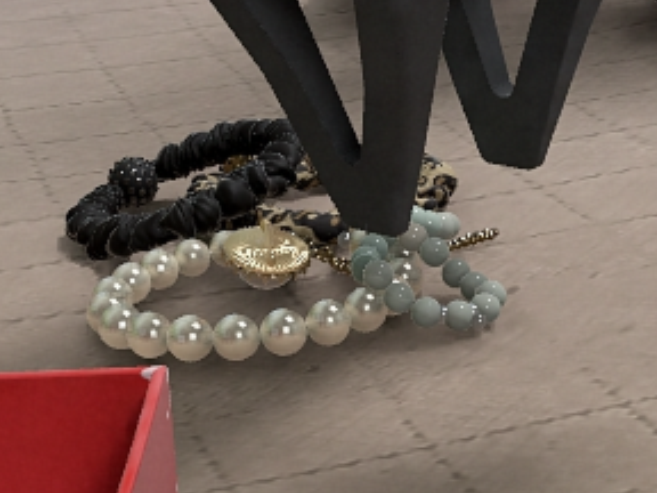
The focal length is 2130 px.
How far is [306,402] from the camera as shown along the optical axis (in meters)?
0.393

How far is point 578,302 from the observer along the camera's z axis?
425mm

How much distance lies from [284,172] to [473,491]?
6.02 inches

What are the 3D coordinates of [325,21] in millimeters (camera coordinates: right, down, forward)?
(-1, -72, 680)

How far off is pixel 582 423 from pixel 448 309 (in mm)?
56

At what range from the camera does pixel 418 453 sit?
0.362 meters

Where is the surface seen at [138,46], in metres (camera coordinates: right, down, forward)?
(-0.060, -0.063, 0.668)

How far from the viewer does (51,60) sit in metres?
0.659

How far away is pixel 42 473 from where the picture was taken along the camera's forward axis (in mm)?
313

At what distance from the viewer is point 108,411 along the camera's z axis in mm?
310

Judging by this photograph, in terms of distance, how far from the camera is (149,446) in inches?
11.27

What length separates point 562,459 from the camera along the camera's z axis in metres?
0.351
